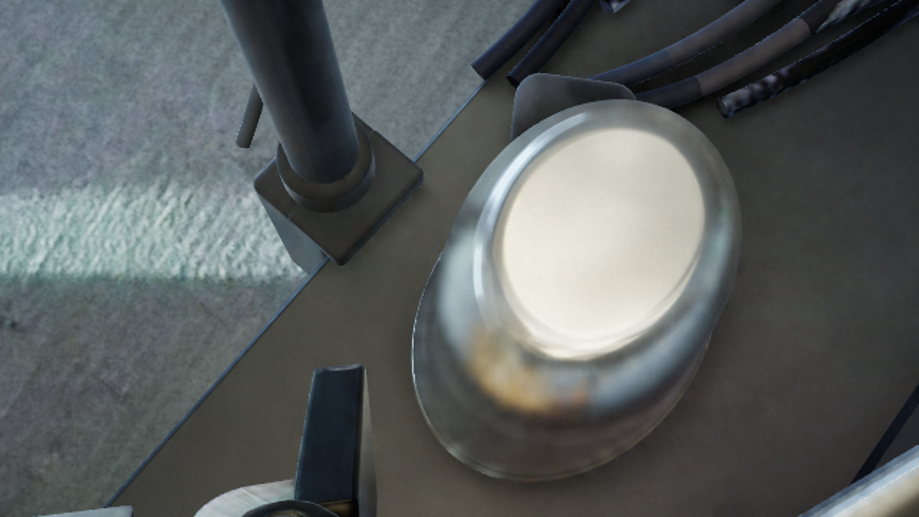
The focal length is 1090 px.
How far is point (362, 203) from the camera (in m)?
0.289
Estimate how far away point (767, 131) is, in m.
0.303
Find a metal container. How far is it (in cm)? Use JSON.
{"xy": [543, 262], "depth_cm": 22.9}
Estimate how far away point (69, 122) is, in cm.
114.3
